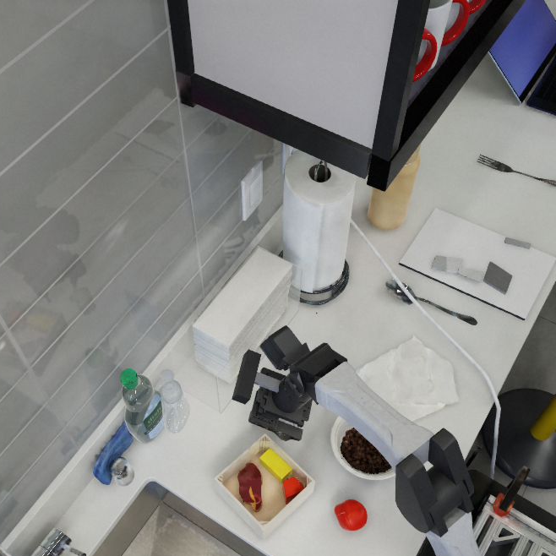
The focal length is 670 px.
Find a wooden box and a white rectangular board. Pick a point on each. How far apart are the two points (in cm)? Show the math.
Wooden box: pixel (277, 510), depth ~ 126.2 cm
White rectangular board: pixel (519, 275), depth ~ 153.3 cm
Offset across the image ~ 73.1 cm
Depth offset = 153.3 - 126.2 = 27.1 cm
Total distance = sqrt(offset across the image**2 + depth offset**2) = sqrt(73.1**2 + 27.1**2) = 78.0 cm
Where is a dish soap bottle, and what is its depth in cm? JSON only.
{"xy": [141, 425], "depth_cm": 126.6}
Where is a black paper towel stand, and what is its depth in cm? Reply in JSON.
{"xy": [344, 276], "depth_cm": 151.3}
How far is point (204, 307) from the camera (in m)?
1.400
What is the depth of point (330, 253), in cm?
138.3
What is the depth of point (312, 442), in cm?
133.8
